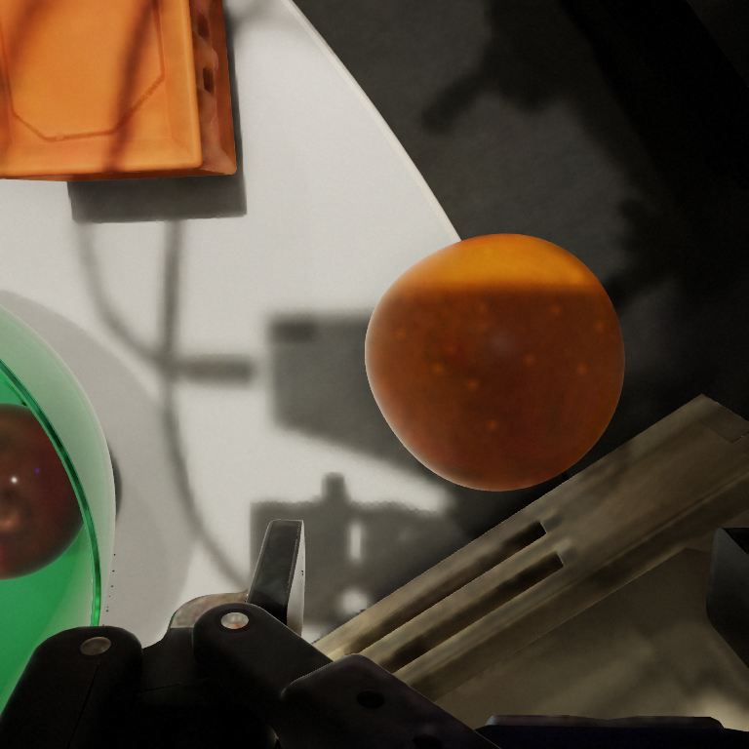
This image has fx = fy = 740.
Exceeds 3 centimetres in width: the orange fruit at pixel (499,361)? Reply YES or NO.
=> YES
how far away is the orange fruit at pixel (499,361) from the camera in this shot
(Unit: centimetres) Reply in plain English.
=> Around 17.3 centimetres.
